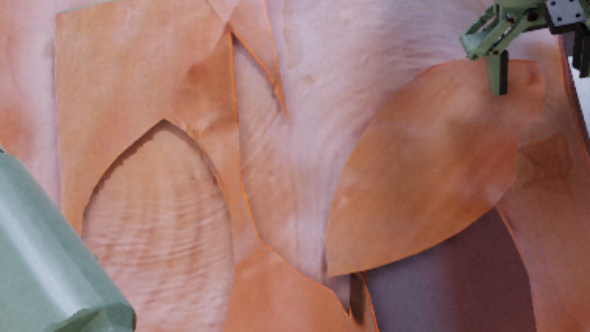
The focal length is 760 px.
Question: i need the depth for the spot at [412, 229]
Answer: 26.7 inches

Question: Depth of the spot at [462, 78] from the viewer?
Answer: 29.5 inches

Question: If I'm looking through this camera, how far away is the spot at [462, 214]?
Answer: 26.9 inches

